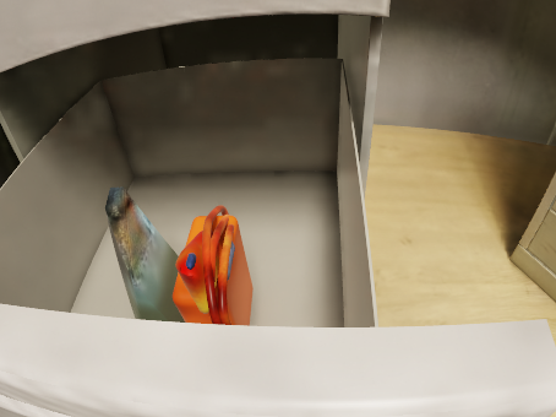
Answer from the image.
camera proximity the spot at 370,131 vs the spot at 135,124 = spot at 370,131
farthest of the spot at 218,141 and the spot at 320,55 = spot at 320,55
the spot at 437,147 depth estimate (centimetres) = 70.4
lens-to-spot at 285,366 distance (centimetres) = 5.3
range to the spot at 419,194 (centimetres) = 59.8
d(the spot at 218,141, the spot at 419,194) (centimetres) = 35.1
